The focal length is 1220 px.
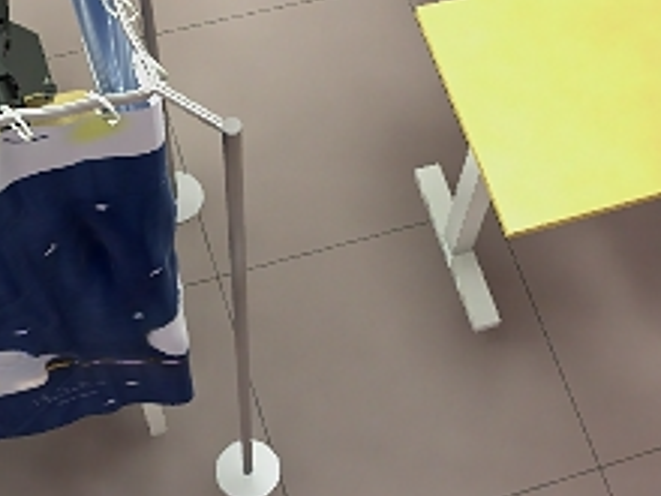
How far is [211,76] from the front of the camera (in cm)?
356.7

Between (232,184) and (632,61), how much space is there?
141.4cm

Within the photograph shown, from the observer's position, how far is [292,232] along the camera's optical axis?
11.037ft

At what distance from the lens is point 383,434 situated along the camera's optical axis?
3128mm

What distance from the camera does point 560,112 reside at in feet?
8.862

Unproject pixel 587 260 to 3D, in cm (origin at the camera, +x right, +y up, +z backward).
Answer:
(71.9, -3.3, -337.4)

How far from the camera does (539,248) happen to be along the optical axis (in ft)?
11.098

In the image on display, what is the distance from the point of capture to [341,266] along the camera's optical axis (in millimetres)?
3328

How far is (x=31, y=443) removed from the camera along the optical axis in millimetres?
3075

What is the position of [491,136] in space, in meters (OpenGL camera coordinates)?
(0.353, 0.243, -2.665)

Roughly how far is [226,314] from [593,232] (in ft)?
3.458

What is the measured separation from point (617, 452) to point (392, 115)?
115.5 cm

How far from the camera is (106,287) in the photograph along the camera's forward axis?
6.933 ft

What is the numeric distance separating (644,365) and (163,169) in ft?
6.142

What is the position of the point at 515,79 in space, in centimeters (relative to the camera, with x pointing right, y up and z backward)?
(41.5, 37.7, -273.2)

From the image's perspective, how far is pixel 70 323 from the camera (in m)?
2.198

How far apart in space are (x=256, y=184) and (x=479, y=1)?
35.61 inches
